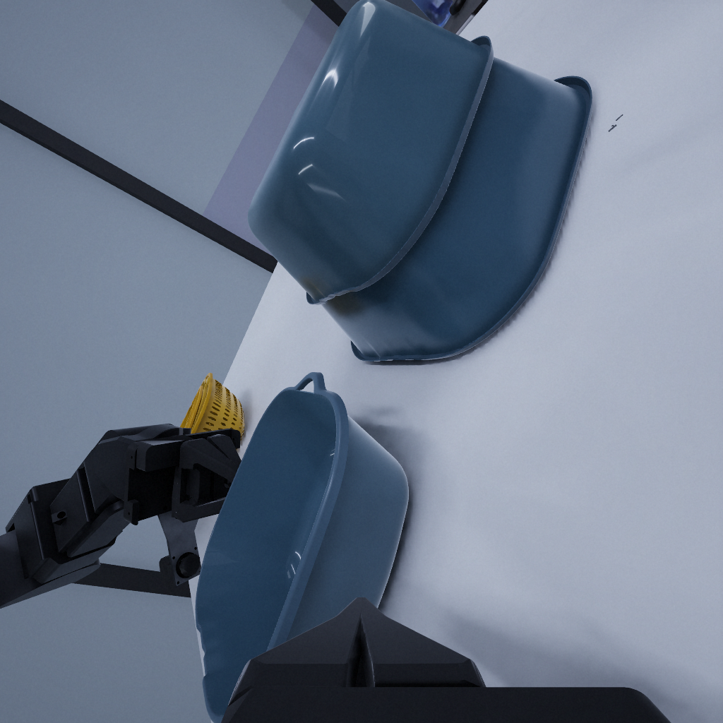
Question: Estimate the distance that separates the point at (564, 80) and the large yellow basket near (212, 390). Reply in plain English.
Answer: Looks like 53.8 cm.

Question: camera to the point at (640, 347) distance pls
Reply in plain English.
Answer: Its depth is about 13.3 cm.

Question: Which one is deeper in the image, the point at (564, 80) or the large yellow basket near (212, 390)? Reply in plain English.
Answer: It's the large yellow basket near (212, 390).

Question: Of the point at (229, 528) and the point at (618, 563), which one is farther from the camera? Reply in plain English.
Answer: That would be the point at (229, 528).

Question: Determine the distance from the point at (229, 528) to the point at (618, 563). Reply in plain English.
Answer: Just about 23.7 cm.

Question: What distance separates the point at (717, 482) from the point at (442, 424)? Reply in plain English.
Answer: Just about 11.6 cm.

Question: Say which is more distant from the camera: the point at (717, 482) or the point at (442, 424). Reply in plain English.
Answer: The point at (442, 424).

